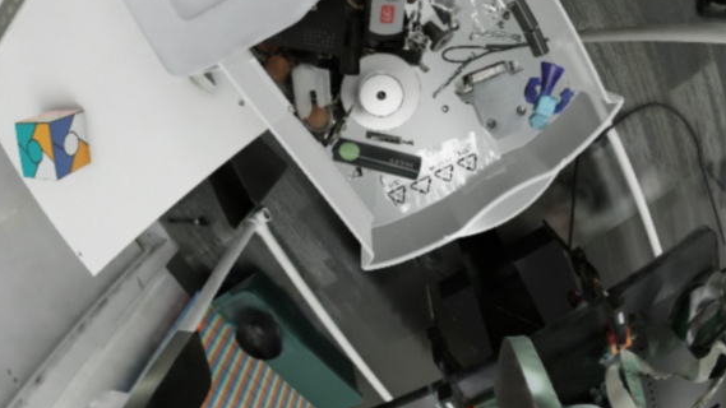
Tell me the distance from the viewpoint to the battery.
Approximately 0.224 metres.
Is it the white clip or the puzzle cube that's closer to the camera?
The white clip.
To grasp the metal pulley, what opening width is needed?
Approximately 0.043 metres.
